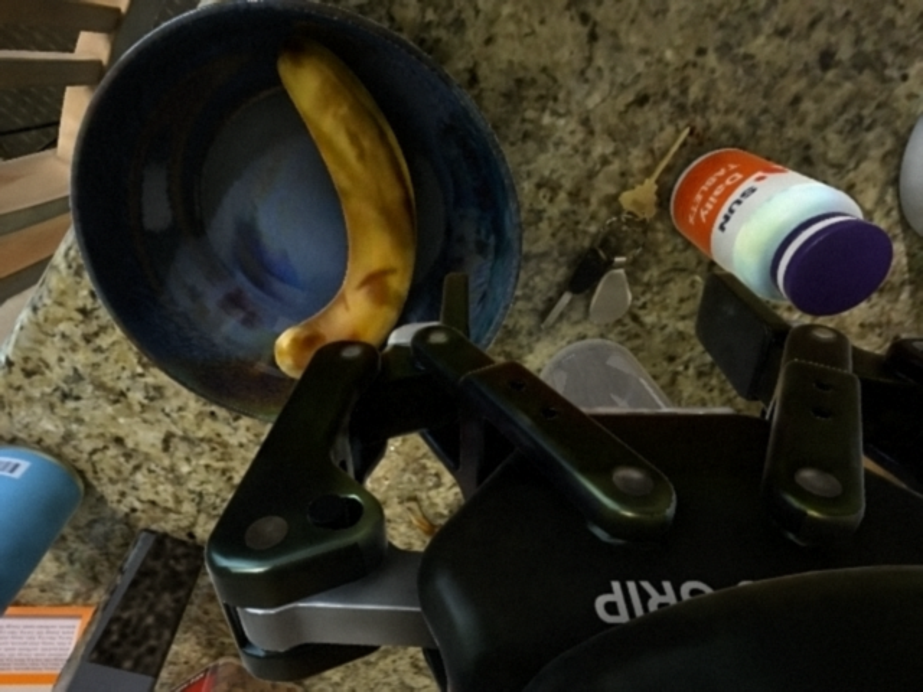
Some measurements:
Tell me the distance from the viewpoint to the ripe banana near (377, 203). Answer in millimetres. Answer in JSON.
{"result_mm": 242}
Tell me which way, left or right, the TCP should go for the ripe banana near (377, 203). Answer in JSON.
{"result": "left"}
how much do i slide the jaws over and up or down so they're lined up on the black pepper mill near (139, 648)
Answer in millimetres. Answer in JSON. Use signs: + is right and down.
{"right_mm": -240, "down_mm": 264}
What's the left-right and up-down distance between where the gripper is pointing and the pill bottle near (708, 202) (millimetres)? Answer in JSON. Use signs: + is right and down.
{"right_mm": 80, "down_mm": 0}
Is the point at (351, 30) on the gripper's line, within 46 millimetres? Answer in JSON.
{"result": false}
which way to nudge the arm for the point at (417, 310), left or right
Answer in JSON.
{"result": "left"}
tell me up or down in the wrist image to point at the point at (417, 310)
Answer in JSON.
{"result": "down"}
